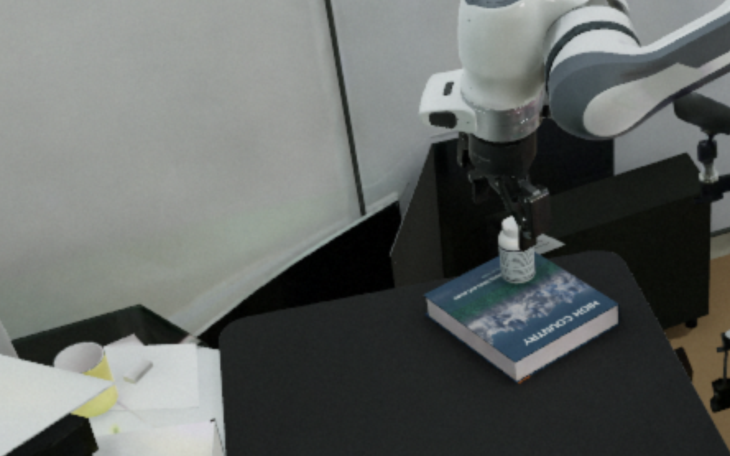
[request] How far off is the white pill bottle at <518, 269> from whoever took this picture?
[reply] 2.04 meters
[request] How far into the scene is the blue book at <498, 326>, counting from the camera?
[reply] 1.97 meters
[request] please estimate depth for the black box at <66, 445>
[reply] 1.62 meters
[request] what depth is the point at <520, 40> at
[reply] 1.26 meters
